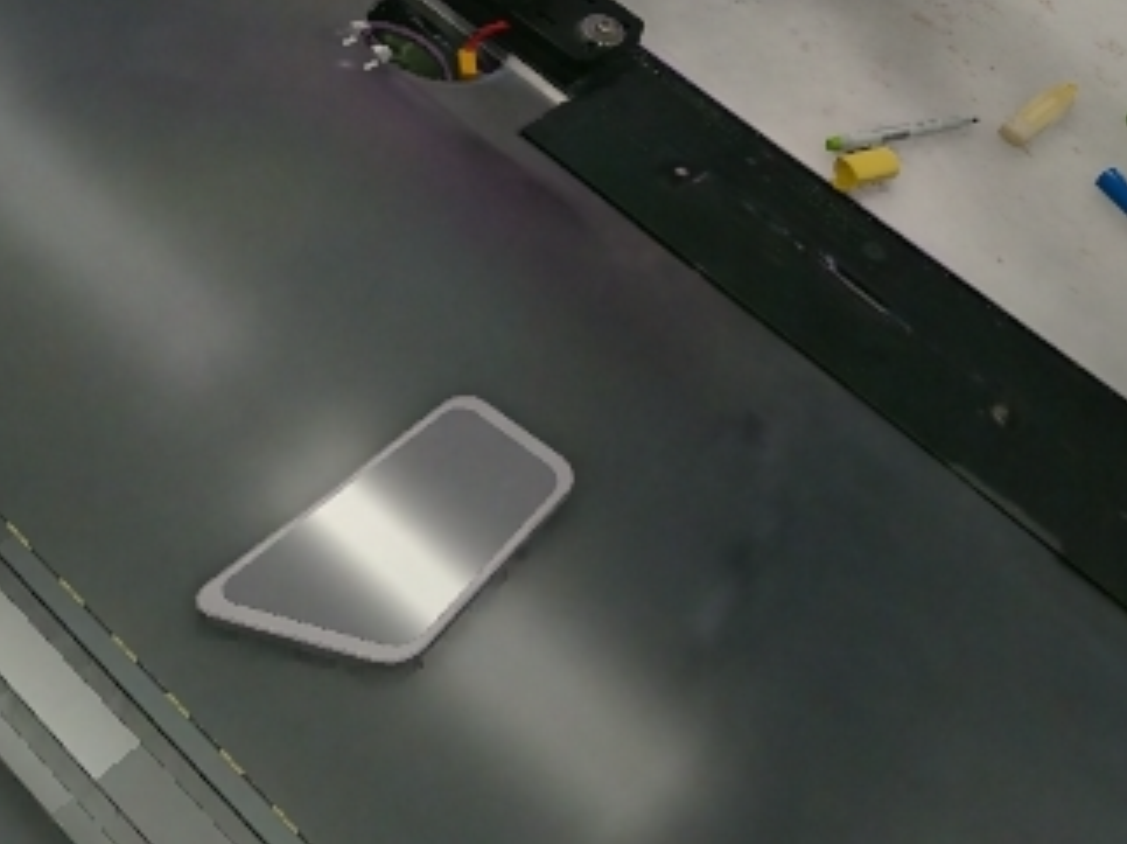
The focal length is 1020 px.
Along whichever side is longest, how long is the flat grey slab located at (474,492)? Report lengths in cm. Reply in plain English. The span of the flat grey slab located at (474,492) along its longest direction is 15.7 cm.
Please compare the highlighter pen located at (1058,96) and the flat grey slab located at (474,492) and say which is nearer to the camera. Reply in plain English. Comparing the highlighter pen located at (1058,96) with the flat grey slab located at (474,492), the nearer to the camera is the flat grey slab.
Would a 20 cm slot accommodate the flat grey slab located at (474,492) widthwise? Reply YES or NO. YES
